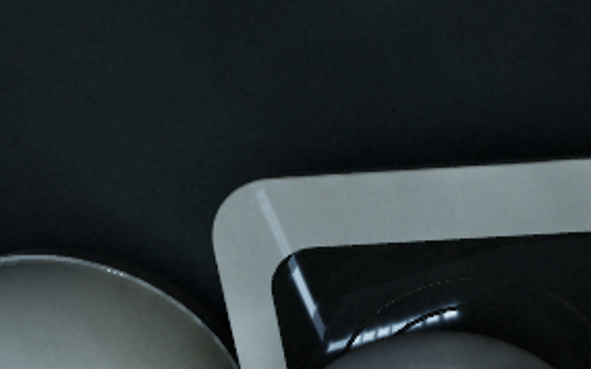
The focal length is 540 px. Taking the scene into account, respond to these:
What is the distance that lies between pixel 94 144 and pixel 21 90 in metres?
0.025

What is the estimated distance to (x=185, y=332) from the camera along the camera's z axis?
19.4 centimetres

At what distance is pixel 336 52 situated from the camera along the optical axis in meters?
0.175

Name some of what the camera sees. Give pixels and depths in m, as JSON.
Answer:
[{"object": "white toy kettle", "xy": [25, 347], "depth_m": 0.172}]

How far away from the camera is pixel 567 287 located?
0.462 feet

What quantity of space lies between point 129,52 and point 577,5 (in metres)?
0.135

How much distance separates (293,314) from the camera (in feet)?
0.536

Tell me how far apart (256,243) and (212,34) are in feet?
0.217

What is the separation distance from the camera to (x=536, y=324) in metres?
0.146

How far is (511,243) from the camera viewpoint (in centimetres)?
14.2

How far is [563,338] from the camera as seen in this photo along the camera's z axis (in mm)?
145

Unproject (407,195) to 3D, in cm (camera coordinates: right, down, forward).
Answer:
(3.1, 0.3, 14.6)

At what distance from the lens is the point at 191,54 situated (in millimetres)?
186

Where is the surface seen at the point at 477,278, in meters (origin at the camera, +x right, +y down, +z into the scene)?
(0.052, 0.027, 0.147)
